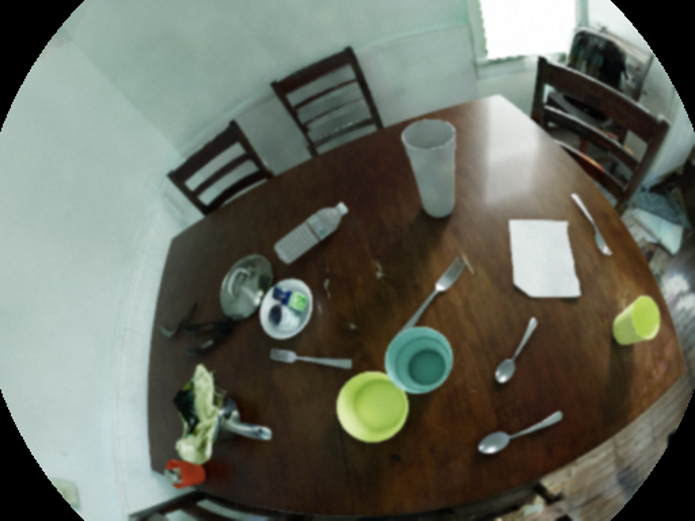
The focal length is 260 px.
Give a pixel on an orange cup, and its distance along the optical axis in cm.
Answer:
(192, 478), 37.9 cm

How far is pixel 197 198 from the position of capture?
1068 mm

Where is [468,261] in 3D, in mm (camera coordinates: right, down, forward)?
(240, 1, 467)

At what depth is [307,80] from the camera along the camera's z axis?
3.327ft

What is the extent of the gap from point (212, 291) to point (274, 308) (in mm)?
325

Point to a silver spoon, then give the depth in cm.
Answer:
(506, 372), 34.4 cm

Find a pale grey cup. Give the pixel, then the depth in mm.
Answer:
(439, 181), 434 mm

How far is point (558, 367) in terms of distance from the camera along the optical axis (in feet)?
1.008

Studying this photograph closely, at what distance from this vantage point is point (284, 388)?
483 mm

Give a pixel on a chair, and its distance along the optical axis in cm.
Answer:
[569, 83], 40.0 cm

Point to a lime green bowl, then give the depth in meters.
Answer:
(367, 421), 0.394 meters

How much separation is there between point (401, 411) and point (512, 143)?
713mm

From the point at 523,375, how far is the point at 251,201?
3.003 feet

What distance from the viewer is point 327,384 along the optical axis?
1.497ft

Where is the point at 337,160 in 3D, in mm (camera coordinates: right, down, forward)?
(-32, -317, 770)

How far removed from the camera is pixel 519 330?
1.211 feet

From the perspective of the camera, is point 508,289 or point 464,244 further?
point 464,244

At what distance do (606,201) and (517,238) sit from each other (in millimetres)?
297

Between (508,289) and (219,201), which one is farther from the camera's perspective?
(219,201)

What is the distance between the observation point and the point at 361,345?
1.546ft

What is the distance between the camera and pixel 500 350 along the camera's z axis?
14.50 inches
